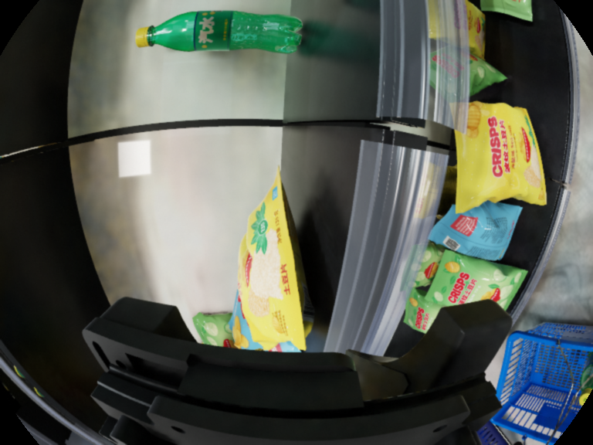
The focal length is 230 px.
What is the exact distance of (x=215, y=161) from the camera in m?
0.369

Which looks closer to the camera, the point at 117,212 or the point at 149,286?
the point at 117,212

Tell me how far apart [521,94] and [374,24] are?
17.57 inches

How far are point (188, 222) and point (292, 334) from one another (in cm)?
29.9

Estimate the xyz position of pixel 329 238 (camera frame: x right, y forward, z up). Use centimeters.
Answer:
(3.1, 22.0, -1.5)

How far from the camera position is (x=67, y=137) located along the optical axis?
0.257 m

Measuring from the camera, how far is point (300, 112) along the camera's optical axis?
27.9cm

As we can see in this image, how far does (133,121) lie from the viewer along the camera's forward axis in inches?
11.73

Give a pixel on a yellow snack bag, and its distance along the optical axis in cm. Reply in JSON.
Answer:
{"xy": [502, 153], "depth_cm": 26.3}

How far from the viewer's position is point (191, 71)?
0.296 meters

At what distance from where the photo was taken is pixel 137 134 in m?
0.309

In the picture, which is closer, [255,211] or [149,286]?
[255,211]

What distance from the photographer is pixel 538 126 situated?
9.72 inches

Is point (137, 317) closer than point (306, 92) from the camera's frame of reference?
Yes

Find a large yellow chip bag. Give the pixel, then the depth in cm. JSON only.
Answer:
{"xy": [271, 297], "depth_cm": 21.8}

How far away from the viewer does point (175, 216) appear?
38.3cm

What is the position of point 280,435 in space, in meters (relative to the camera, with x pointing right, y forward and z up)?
(-0.002, 0.021, -0.027)

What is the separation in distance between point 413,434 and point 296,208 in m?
0.308

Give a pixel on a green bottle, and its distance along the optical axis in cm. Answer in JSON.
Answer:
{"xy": [206, 24], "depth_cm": 20.2}

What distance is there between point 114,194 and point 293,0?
18.15 inches

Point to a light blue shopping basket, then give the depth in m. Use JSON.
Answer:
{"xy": [509, 343], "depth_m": 0.322}
